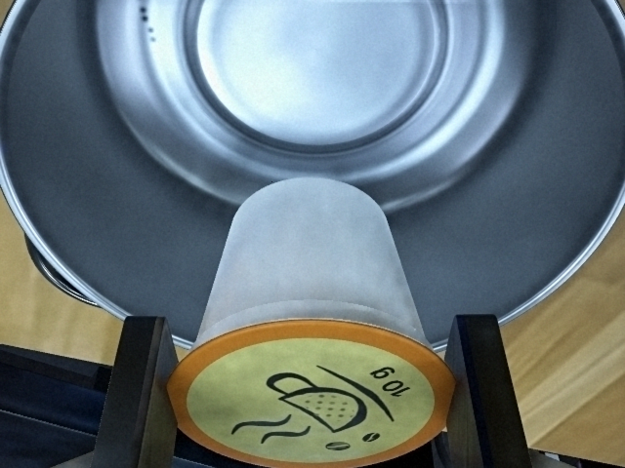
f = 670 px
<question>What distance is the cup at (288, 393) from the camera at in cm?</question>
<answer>11.3 cm.</answer>
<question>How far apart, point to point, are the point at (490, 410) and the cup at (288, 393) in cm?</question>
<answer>3.3 cm.</answer>
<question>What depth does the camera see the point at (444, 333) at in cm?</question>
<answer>16.5 cm.</answer>
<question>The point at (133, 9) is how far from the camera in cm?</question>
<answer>16.0 cm.</answer>
